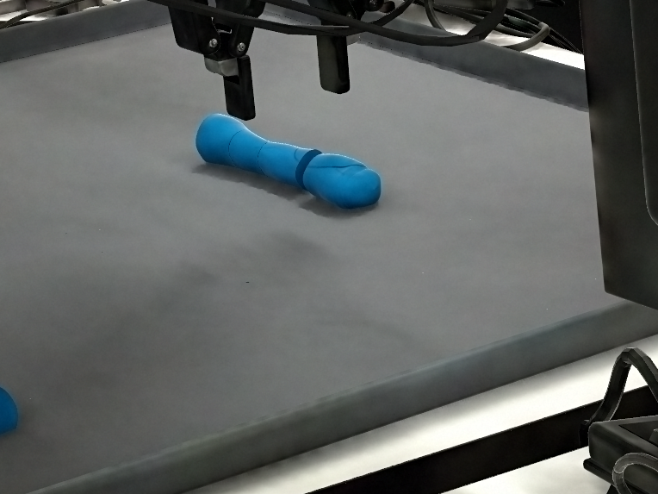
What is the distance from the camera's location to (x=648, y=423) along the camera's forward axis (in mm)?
1104

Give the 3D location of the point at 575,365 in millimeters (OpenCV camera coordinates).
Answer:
(121, 58, 1234)

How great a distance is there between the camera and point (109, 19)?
6.390 feet

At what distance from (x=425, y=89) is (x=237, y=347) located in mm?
478

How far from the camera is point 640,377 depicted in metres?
1.213

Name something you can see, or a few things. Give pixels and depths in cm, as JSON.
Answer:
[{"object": "blue rounded block", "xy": [328, 184], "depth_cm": 148.5}]

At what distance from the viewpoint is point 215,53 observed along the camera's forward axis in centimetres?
139.8

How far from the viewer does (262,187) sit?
1.545m

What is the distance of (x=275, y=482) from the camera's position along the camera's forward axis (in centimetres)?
113.3

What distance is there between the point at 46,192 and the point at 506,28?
43.9 centimetres

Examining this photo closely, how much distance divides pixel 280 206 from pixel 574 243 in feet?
0.658

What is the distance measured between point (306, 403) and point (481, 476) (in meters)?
0.089

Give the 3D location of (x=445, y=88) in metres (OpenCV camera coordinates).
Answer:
(0.080, -0.109, 1.723)

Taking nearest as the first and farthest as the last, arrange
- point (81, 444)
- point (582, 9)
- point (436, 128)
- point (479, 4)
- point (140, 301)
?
point (582, 9) < point (81, 444) < point (140, 301) < point (436, 128) < point (479, 4)

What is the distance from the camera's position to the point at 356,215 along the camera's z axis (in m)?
1.476

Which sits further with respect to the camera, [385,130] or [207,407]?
[385,130]

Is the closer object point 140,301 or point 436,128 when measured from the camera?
point 140,301

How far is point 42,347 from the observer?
1.315 m
